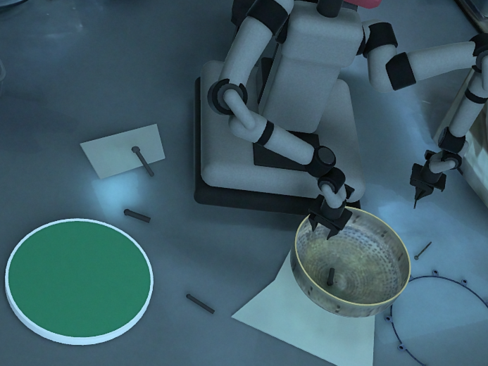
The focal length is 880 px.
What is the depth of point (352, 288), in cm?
246.7
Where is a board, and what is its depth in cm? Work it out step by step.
Pixel: (110, 163)
Edges: (89, 161), (161, 142)
Apparent span = √((161 − 89)² + (161 − 142)²) = 74 px
Physical span ≈ 23.2 cm
Depth = focal length × physical span ÷ apparent span = 880 × 23.2 ÷ 74 = 275.9 cm
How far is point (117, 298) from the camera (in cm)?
224.8
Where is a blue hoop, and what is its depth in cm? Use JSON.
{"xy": [461, 283], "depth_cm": 259.1}
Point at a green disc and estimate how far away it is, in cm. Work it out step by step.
Pixel: (85, 274)
Edges: (5, 281), (153, 281)
Apparent span = 153 − 5 = 148 px
Physical span ≈ 37.3 cm
Depth = focal length × physical span ÷ apparent span = 880 × 37.3 ÷ 148 = 221.8 cm
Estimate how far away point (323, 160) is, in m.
2.152
